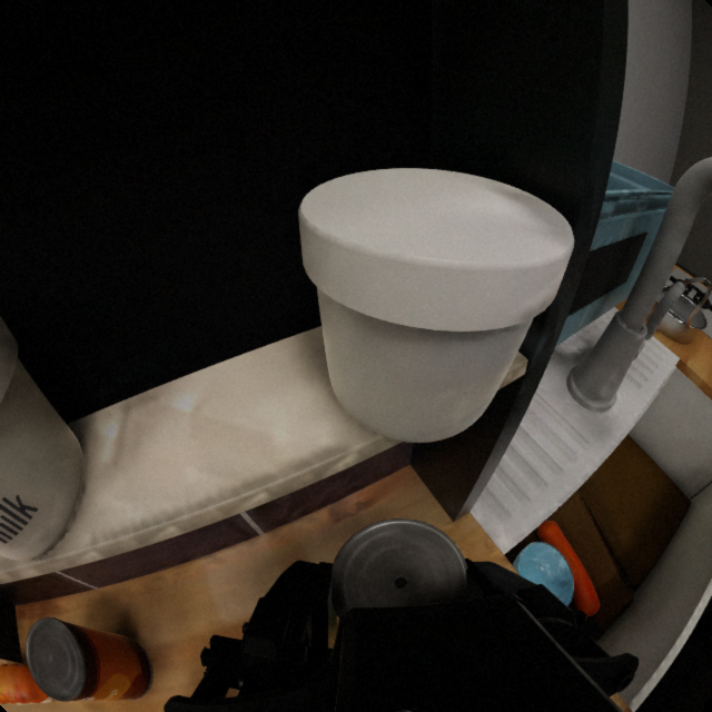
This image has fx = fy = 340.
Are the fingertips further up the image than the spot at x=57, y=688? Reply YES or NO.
YES.

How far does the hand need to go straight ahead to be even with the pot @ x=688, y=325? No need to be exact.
14 cm along the approach axis.

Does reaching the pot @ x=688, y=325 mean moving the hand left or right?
Easy: right.

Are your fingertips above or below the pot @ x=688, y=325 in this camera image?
The fingertips appear below the pot @ x=688, y=325 in the camera image.

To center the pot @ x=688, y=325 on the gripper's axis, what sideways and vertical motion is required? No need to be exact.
It's 36 cm to the right and 14 cm up in the gripper's frame.

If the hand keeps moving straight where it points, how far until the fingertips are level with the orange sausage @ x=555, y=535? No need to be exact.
It's 18 cm.

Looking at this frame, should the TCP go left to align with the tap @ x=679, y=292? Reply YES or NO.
NO

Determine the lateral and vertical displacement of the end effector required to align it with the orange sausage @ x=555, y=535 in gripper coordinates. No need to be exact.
In the gripper's frame, pointing the fingers straight at the orange sausage @ x=555, y=535 calls for a shift of 18 cm to the right and 7 cm down.

